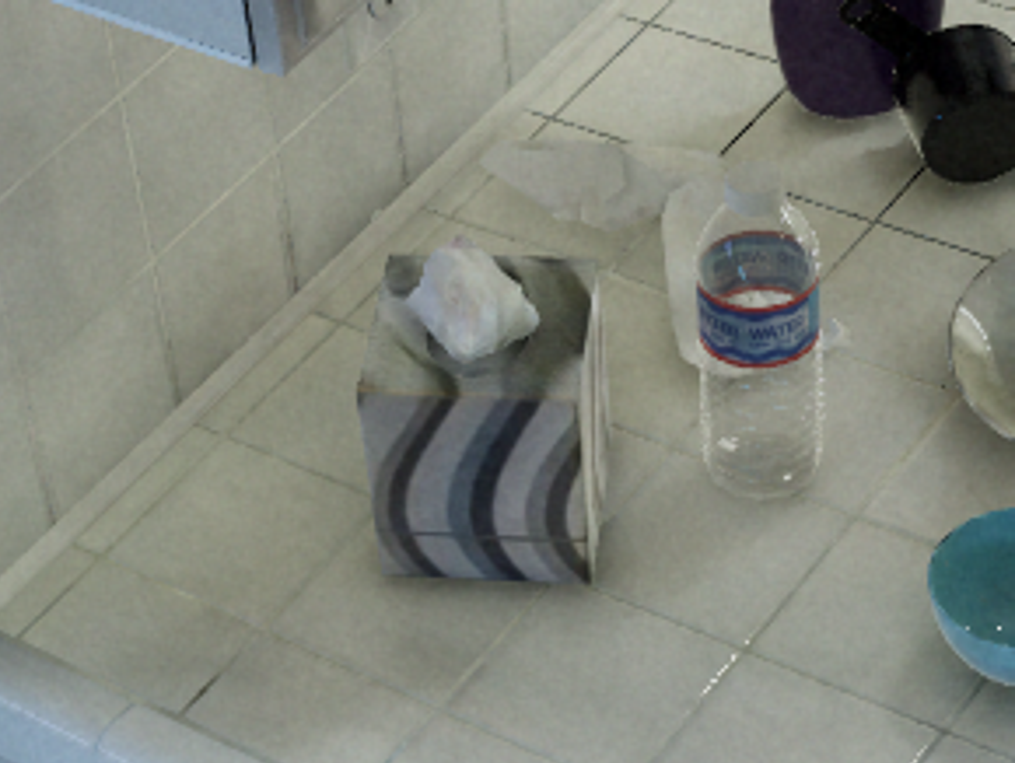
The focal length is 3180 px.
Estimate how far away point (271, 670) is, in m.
1.66
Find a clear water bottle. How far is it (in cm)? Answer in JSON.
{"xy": [754, 411], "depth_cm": 164.5}
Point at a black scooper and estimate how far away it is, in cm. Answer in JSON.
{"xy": [960, 120], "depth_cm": 182.0}
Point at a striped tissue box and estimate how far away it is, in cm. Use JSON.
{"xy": [474, 442], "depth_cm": 161.4}
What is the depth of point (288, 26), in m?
1.21
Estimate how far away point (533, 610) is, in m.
1.66
